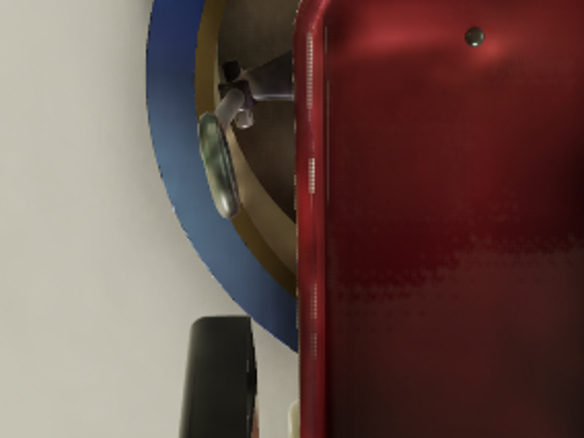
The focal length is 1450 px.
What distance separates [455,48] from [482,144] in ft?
0.044

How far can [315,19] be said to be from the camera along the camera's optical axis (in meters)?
0.170

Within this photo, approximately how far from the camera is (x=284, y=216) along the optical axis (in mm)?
220

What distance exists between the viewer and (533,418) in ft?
0.668

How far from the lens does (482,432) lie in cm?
20.4

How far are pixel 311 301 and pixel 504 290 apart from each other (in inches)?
1.33

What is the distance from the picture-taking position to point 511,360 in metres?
0.201

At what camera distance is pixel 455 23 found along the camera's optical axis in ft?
0.621

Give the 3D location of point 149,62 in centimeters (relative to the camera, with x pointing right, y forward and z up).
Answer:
(-1.9, 18.9, 2.0)

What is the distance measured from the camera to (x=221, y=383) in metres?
0.141

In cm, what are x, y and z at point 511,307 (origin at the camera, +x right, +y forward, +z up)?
(3.0, 19.9, -1.2)

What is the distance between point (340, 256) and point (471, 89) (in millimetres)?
28

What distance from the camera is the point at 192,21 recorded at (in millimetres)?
188

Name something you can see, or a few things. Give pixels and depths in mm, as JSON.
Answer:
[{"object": "red toy wagon", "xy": [513, 112], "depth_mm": 192}]
